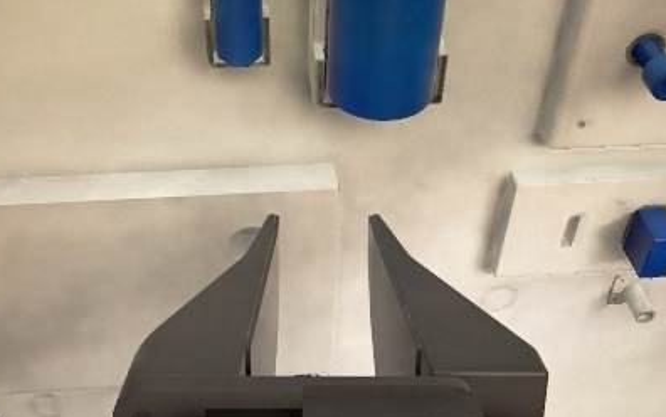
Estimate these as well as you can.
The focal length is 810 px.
<question>Say whether the spot at pixel (306,328) is located less than 41 cm from the camera that shot this.</question>
<answer>Yes.</answer>
<question>depth of the spot at pixel (618,170)</question>
<answer>Around 30.4 cm.</answer>
<question>Of the spot at pixel (545,246) and the spot at pixel (140,377), which has the smaller depth?</question>
<answer>The spot at pixel (140,377).</answer>
<question>what is distance of the spot at pixel (646,116) to the camera</question>
<answer>Around 28.1 cm.</answer>
<question>Checking: how far is the spot at pixel (436,153) from the spot at pixel (280,163)?</question>
<answer>Around 5.6 cm.</answer>
<question>what is distance of the spot at pixel (436,153) to the camera</question>
<answer>Around 29.3 cm.</answer>
<question>Tell me if the spot at pixel (280,163) is beyond 50 cm from the camera.</question>
<answer>No.</answer>
<question>So how far is the spot at pixel (140,377) from the spot at pixel (646,116)?</question>
<answer>Around 20.9 cm.</answer>
